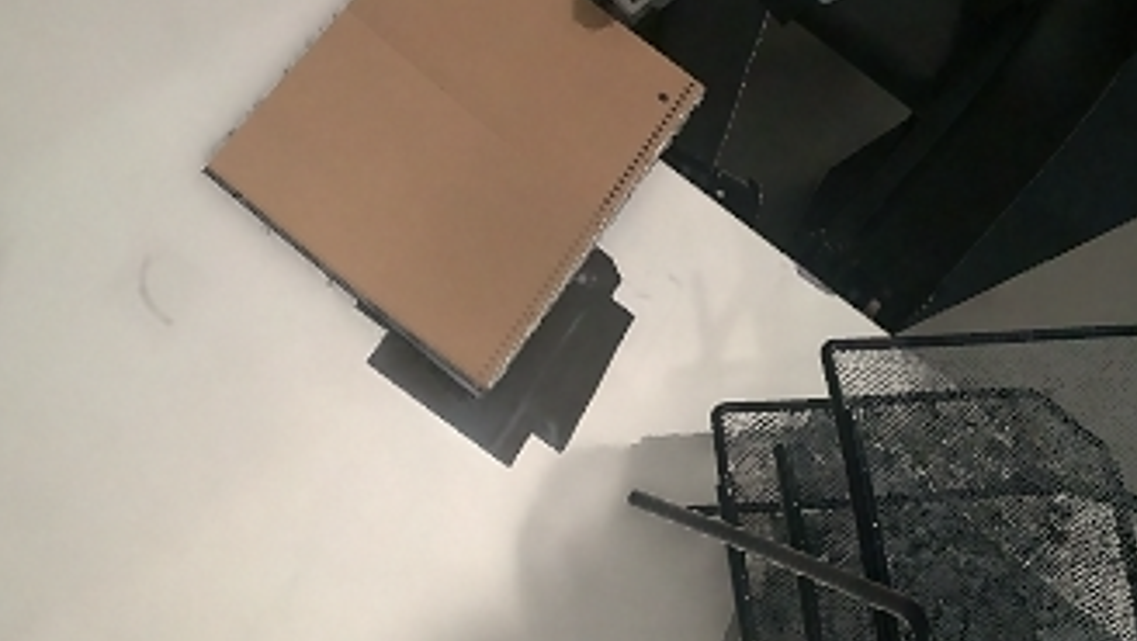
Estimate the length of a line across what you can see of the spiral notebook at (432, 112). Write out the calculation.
Actual size ≈ 20.1 cm
Edge pixels: (329, 26), (592, 245)
Size in pixels = √((592 - 329)² + (245 - 26)²) = 342 px
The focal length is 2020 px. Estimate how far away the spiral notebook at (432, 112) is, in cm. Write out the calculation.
Depth = focal length · actual size / size in pixels = 2020 · 20.1 / 342 = 118.7 cm
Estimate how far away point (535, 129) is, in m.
1.206
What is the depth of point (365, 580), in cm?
108.5
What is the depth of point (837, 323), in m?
1.257
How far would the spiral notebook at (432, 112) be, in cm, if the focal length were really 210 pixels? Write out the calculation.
Depth = focal length · actual size / size in pixels = 210 · 20.1 / 342 = 12.3 cm
